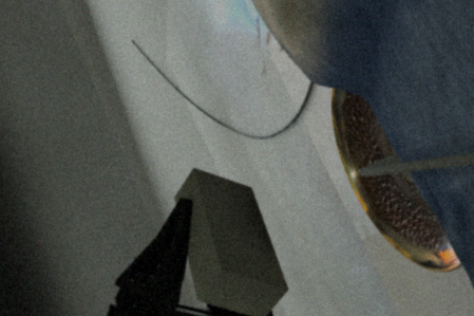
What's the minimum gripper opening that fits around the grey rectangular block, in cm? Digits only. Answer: 6.0
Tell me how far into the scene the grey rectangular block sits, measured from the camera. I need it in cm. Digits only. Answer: 35.9
